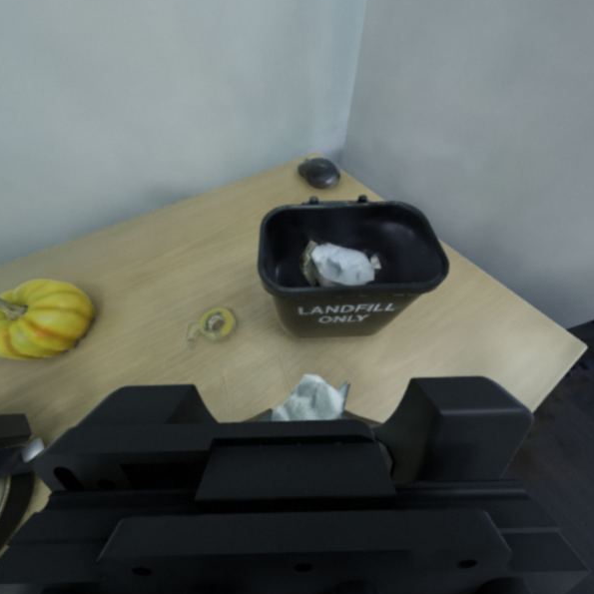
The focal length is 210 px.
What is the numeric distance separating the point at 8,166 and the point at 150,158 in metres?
0.238

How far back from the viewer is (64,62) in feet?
1.224

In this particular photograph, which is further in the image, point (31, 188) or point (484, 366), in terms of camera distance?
point (31, 188)

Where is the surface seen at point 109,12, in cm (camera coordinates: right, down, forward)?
(-30.7, -46.6, 36.5)

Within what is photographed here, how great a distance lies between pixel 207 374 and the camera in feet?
1.019

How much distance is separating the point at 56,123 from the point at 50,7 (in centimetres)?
15.5

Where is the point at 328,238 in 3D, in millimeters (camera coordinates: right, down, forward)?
(46, -81, 293)

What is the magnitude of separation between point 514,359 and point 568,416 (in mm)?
1184

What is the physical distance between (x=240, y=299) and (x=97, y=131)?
0.465 m

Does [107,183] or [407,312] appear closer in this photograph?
[407,312]

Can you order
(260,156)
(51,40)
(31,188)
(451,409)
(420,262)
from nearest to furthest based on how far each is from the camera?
(451,409), (420,262), (51,40), (31,188), (260,156)

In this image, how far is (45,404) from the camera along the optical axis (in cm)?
29.4

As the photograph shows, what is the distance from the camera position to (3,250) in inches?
19.28

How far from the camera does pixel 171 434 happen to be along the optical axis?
0.120 feet

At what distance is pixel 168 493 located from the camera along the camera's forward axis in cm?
3.4

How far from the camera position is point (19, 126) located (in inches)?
15.40

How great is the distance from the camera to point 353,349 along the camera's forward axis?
1.067ft

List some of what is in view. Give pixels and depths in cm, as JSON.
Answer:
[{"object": "black landfill bin", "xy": [352, 313], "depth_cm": 24.4}, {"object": "white tissue", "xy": [347, 270], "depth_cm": 27.7}, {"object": "dark computer mouse", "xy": [324, 173], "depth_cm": 52.4}, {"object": "yellow pumpkin", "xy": [42, 309], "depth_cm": 30.2}, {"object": "small yellow tape roll", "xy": [227, 318], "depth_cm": 34.1}, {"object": "paper trash", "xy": [304, 268], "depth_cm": 27.9}]
